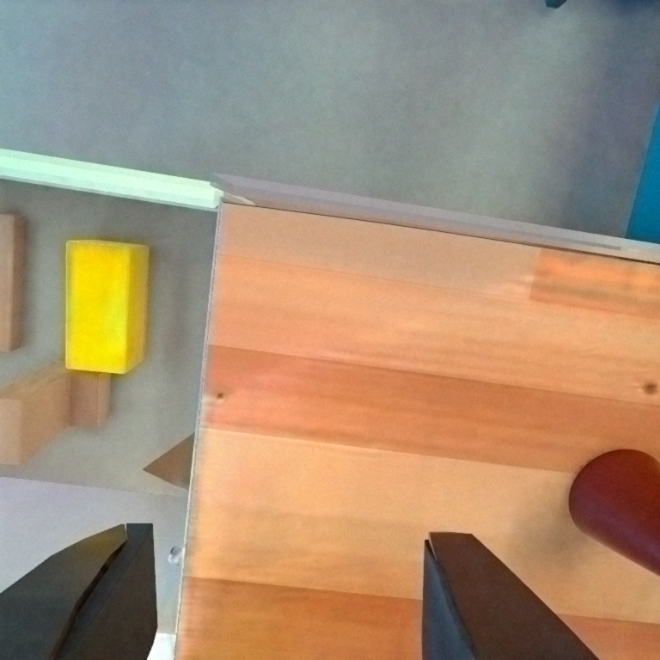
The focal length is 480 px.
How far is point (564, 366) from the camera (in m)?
0.168
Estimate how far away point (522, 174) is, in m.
0.678
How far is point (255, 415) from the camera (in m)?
0.167
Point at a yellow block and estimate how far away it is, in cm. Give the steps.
Location: (103, 276)
Opposite edges: (103, 371), (108, 241)
Apparent span = sqrt((108 - 103)^2 + (371 - 241)^2) = 130 px
Real span: about 6.1 cm
Depth = focal length * real span / apparent span = 480 * 6.1 / 130 = 22.5 cm
